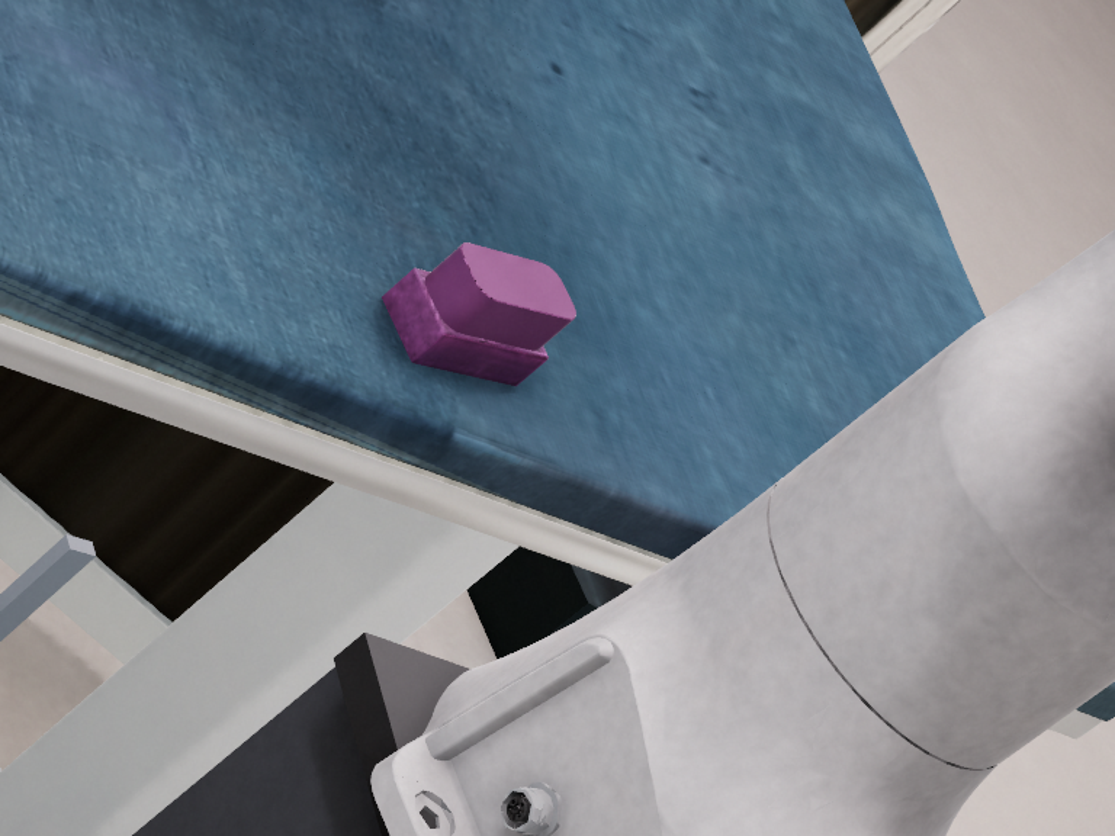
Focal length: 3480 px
Query: What's the minimum gripper opening that fits around the purple toy block?
Result: 0.2 feet
Query: From where this photo was taken, how far away is the purple toy block?
Result: 4.1 feet
